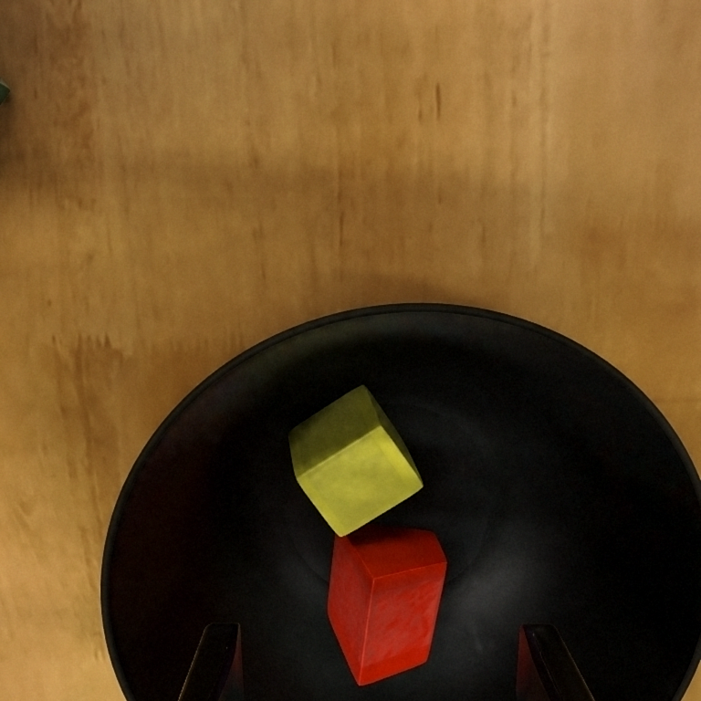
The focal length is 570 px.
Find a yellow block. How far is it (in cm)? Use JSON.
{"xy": [347, 446], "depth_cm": 18.4}
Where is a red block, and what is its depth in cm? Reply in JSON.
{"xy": [378, 577], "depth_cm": 18.4}
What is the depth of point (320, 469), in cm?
18.5
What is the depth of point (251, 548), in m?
0.219
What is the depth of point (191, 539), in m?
0.199
